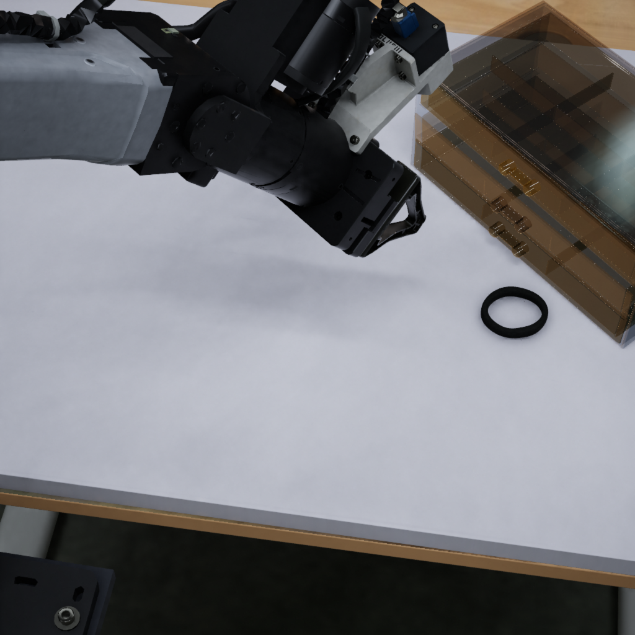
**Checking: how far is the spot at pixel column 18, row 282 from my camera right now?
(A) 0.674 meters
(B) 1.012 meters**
(B) 1.012 meters

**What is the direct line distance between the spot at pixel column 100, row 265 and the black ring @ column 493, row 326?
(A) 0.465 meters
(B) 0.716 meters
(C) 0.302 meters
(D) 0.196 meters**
(C) 0.302 meters

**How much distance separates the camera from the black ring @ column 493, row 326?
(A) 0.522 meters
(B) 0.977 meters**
(B) 0.977 meters

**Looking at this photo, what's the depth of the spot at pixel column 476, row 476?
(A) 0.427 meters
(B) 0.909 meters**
(B) 0.909 meters

